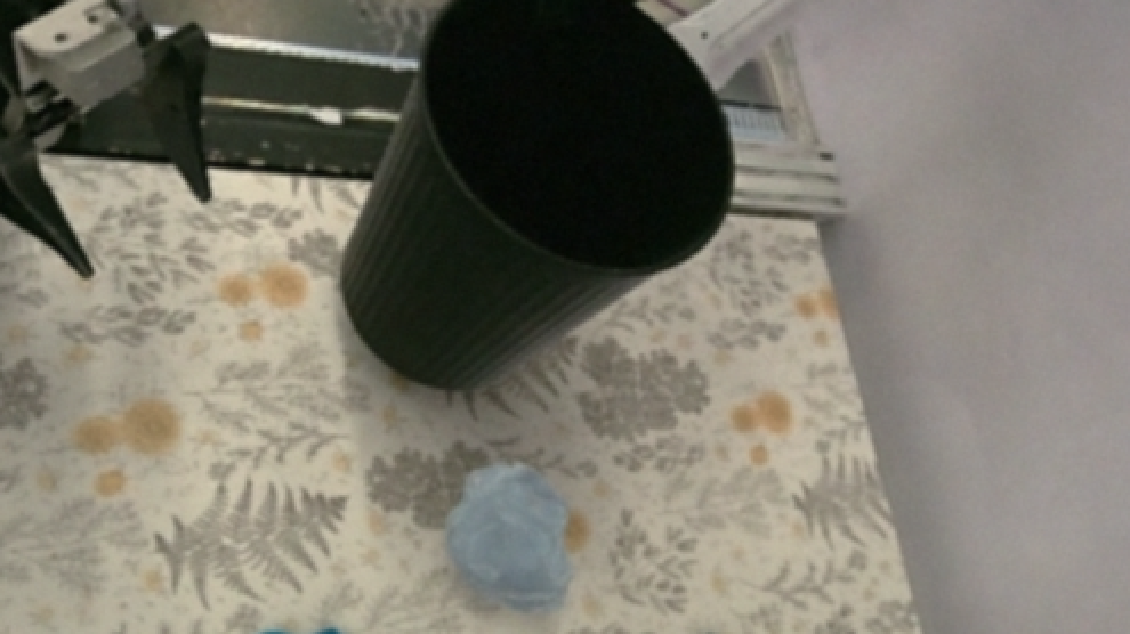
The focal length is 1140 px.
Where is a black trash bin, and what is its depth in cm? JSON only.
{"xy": [517, 163], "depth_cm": 97.6}
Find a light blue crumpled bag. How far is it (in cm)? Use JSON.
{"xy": [517, 523], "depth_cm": 89.6}
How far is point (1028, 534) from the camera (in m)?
1.090
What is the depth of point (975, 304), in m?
1.142
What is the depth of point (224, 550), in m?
0.879
